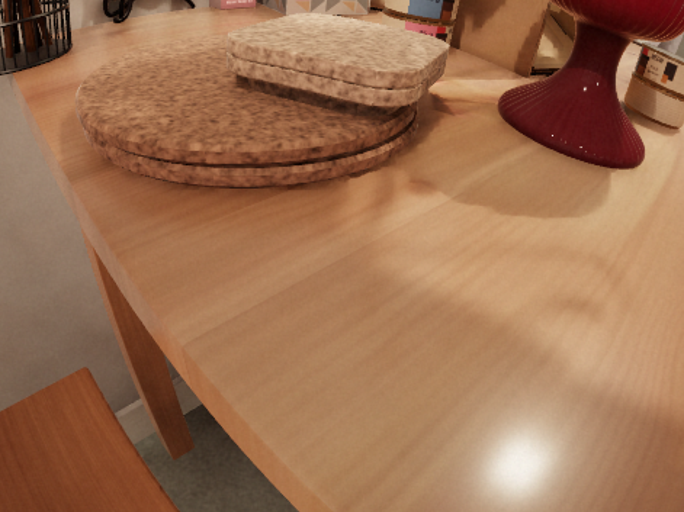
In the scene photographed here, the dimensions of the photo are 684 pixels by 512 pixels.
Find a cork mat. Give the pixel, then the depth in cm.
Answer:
(131, 115), 18.3 cm

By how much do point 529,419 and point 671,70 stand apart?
37.0 cm

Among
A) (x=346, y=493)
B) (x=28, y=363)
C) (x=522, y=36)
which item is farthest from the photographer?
(x=28, y=363)

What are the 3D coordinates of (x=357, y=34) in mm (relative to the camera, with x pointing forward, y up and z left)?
(227, 118, -7)

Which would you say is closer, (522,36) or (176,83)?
(176,83)

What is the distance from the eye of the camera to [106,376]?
0.69 metres

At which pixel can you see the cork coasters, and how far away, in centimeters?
(408,61), 19.3 centimeters

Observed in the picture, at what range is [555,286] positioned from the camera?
15.4cm

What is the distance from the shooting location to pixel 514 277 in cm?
15.5

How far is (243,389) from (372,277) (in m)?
0.06

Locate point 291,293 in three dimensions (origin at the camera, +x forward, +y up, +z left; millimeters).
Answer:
(140, -11, 15)

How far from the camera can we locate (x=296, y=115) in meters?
0.20

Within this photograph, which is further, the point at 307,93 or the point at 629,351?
the point at 307,93

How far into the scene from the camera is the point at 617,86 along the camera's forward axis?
1.422 feet

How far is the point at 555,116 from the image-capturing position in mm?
249

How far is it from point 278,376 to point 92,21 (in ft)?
1.55

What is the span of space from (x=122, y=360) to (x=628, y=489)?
75.7 cm

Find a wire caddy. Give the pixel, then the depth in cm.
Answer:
(61,48), 31.9 cm

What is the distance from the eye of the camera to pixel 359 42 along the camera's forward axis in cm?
21.1

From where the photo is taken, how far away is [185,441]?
0.79m
